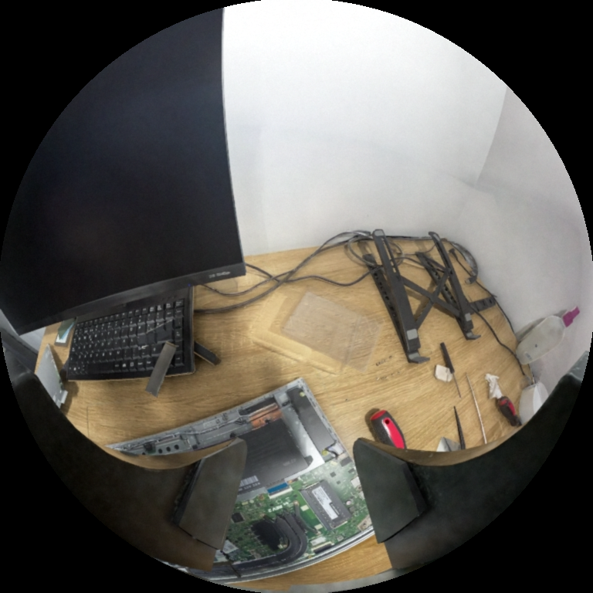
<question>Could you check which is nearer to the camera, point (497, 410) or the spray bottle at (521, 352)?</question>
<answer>The nearer one is point (497, 410).</answer>
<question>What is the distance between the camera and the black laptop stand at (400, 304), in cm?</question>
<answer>It's roughly 29 cm from the lens.</answer>
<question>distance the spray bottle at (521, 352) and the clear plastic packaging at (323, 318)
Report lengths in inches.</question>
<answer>About 18 in.</answer>
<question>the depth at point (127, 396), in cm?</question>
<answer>The depth is 22 cm.</answer>
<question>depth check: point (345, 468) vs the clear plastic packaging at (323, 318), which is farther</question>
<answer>That's the clear plastic packaging at (323, 318).</answer>
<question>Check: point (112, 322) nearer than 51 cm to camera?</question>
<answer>Yes.</answer>
